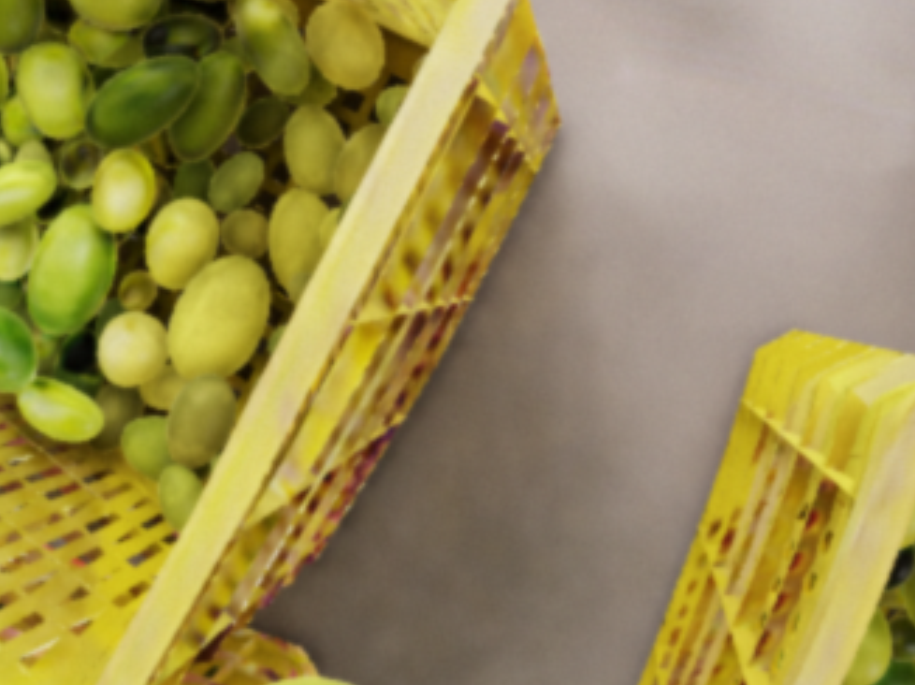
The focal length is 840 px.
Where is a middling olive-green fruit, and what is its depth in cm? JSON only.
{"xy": [211, 419], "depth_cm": 45.3}
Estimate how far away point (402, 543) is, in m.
0.495
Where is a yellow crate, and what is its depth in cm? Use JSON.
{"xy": [293, 473], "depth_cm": 30.2}
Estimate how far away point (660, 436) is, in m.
0.457
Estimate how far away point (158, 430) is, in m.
0.476
